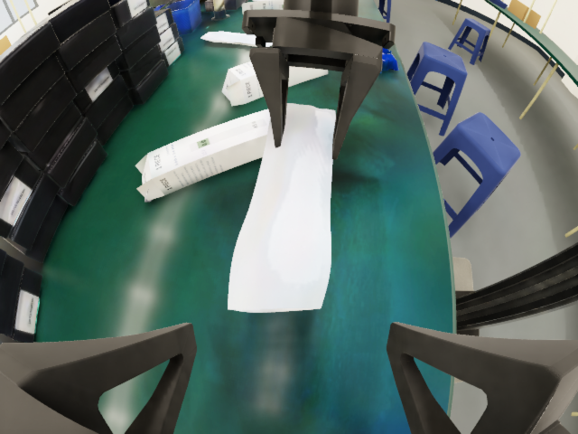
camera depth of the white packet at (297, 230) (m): 0.144
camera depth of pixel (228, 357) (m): 0.207
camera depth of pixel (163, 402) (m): 0.065
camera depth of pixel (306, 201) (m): 0.156
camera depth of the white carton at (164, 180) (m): 0.260
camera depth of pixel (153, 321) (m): 0.219
